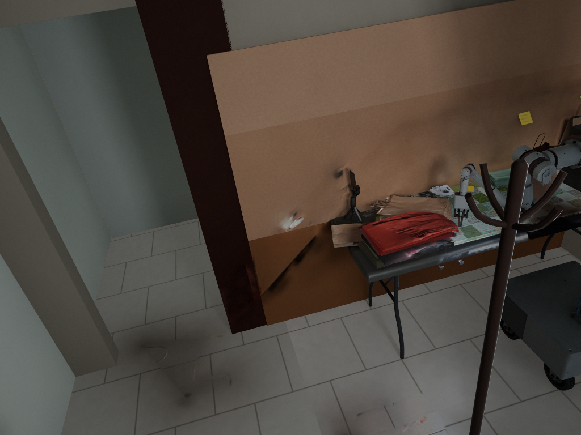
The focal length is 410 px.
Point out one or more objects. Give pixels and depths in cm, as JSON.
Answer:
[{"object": "dark grey fabric", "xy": [404, 254], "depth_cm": 201.4}]

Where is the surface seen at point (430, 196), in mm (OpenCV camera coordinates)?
(886, -131, 2614)

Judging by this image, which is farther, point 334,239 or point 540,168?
point 334,239

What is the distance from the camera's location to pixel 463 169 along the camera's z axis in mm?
2126

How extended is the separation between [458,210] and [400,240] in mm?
462

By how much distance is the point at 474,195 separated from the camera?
2574mm

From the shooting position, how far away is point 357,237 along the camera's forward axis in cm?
234.5

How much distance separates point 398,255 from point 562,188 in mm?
1272

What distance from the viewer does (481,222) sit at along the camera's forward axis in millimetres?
2313

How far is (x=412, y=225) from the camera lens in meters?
2.13

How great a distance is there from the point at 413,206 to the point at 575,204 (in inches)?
35.02

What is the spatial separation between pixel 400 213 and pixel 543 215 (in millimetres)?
774

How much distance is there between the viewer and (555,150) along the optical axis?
177.1 centimetres

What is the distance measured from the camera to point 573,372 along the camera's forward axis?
2.07 meters

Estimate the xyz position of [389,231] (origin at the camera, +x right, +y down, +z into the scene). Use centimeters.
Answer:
(50.4, 7.4, 209.9)

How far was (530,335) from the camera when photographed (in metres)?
2.23

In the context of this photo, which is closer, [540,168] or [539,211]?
[540,168]

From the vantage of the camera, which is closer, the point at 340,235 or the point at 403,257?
the point at 403,257
